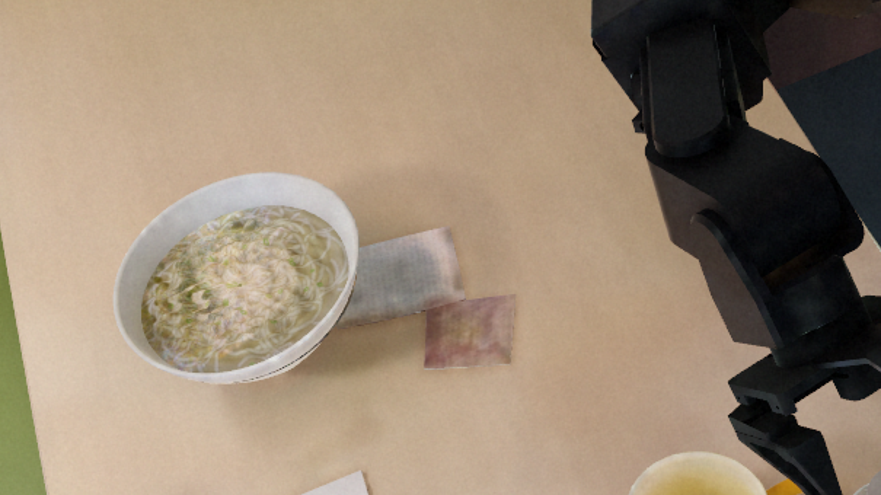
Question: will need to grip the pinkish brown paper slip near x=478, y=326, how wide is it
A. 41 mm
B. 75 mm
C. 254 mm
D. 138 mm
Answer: B

